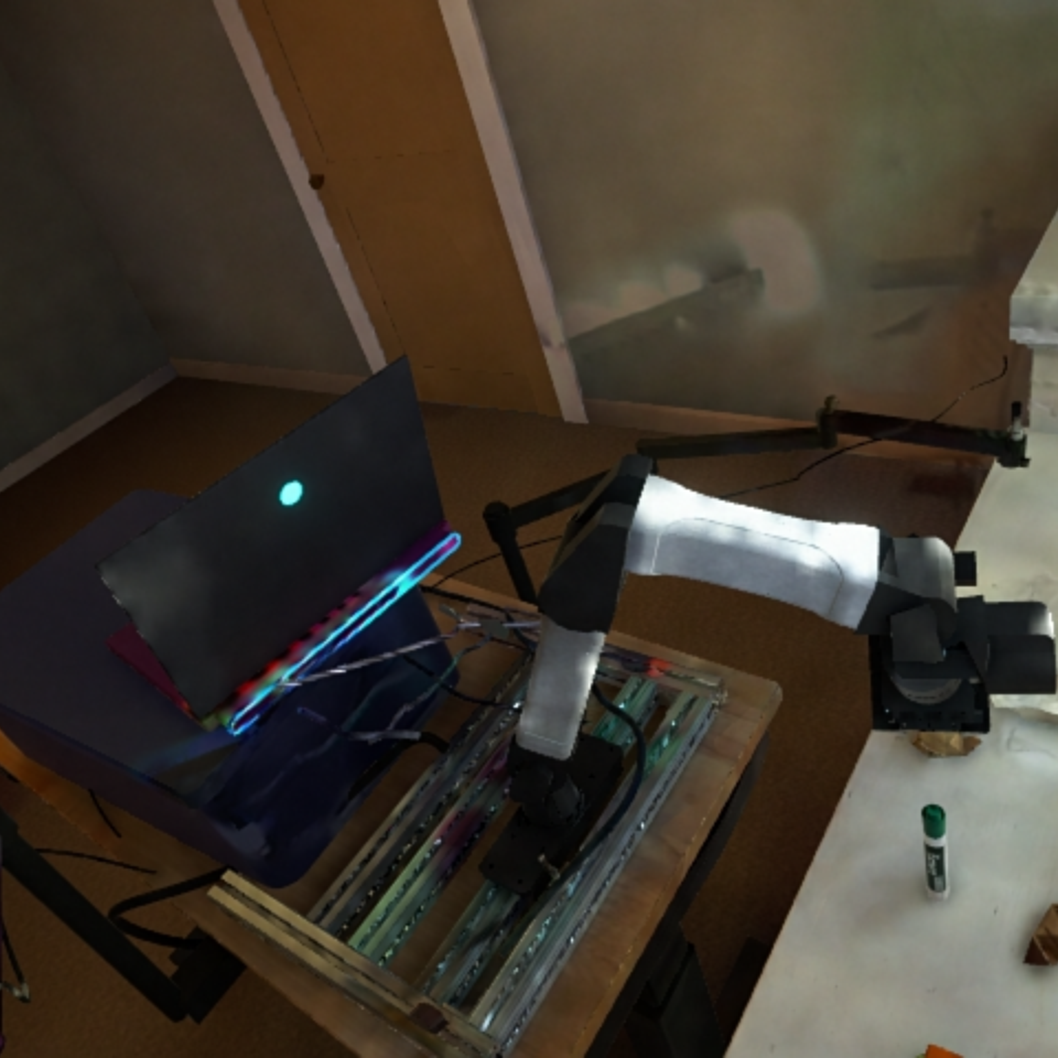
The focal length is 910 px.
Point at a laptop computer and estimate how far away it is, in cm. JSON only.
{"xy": [210, 611], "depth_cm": 91.2}
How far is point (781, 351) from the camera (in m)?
2.707
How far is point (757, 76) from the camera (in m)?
2.243
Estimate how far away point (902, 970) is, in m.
0.750
